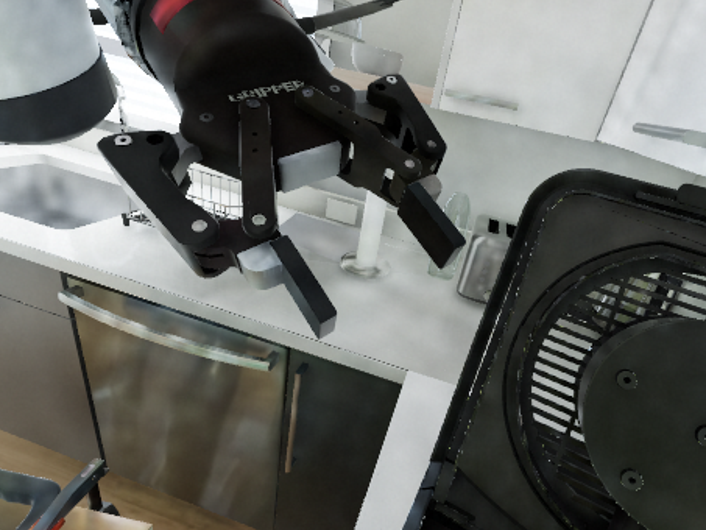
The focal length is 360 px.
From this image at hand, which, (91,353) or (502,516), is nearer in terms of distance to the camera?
(502,516)

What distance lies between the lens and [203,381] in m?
1.015

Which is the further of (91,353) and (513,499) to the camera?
(91,353)

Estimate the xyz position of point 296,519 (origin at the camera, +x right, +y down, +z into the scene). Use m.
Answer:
(-0.126, 0.737, 1.122)

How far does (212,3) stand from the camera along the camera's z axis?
0.530 feet

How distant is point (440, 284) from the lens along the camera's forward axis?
3.524ft

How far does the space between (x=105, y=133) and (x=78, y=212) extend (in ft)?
1.101

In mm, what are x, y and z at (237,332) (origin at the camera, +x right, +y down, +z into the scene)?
(-235, 153, 902)

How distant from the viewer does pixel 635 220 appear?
13.5cm

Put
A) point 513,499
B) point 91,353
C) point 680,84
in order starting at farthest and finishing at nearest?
point 91,353 > point 680,84 > point 513,499

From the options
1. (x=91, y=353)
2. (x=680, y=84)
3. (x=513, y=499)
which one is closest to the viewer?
(x=513, y=499)

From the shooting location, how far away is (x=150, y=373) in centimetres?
107.7

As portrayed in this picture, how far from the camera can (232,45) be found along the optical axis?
16.4 cm

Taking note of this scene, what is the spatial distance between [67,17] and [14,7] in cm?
2.6

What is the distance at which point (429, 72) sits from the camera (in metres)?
1.095

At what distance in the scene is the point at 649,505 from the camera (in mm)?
112

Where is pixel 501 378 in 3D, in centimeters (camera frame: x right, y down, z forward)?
(7.3, 5.2, 15.9)

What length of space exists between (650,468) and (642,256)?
0.258 feet

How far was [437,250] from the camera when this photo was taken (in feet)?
0.518

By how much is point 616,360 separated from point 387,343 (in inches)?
27.71

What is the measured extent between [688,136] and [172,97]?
498 millimetres

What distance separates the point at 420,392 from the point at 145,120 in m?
1.491
